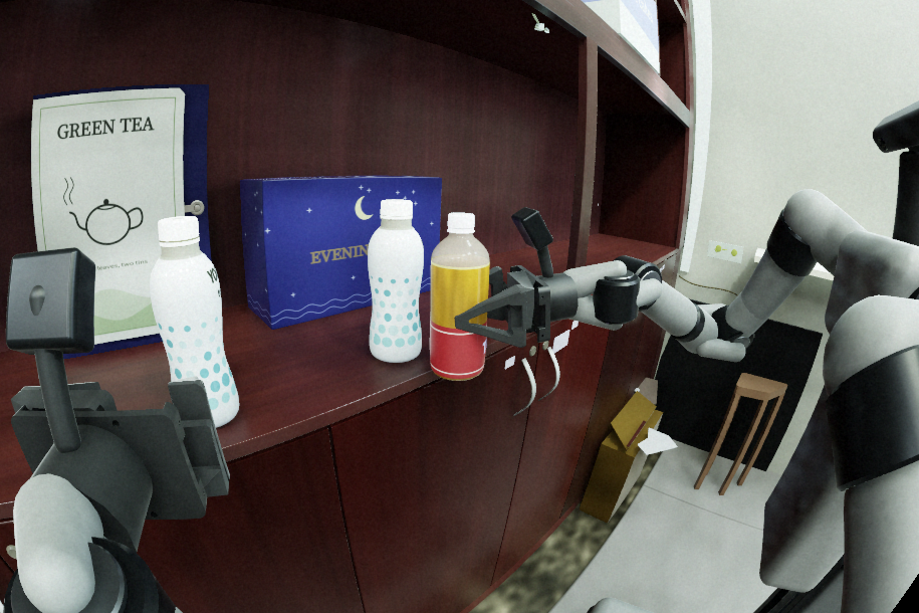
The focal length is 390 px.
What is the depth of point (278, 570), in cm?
35.4
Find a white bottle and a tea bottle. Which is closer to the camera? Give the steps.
White bottle: at (182, 332), depth ≈ 28.8 cm
Tea bottle: at (455, 352), depth ≈ 42.3 cm
Compare the depths: 28.8 < 42.3
Closer: white bottle
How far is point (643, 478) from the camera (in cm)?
135.9
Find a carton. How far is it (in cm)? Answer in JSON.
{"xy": [624, 439], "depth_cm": 112.6}
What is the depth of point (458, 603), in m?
0.747
